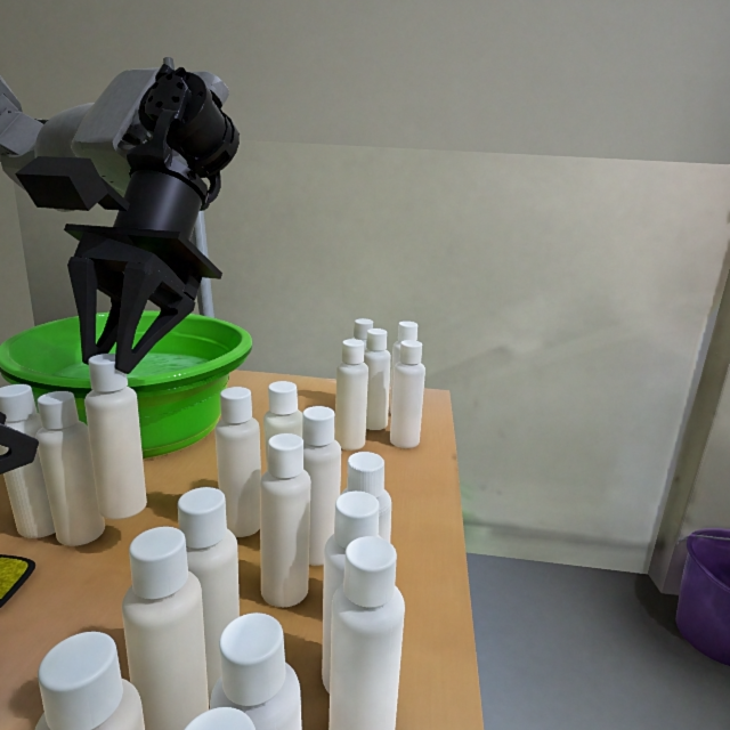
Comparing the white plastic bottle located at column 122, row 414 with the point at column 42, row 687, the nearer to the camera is the point at column 42, row 687.
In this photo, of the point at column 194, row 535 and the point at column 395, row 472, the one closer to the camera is the point at column 194, row 535.
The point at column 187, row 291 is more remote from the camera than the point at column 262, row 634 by 20.9 cm.
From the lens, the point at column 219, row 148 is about 45.0 cm away.
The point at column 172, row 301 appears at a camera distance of 42.0 cm.
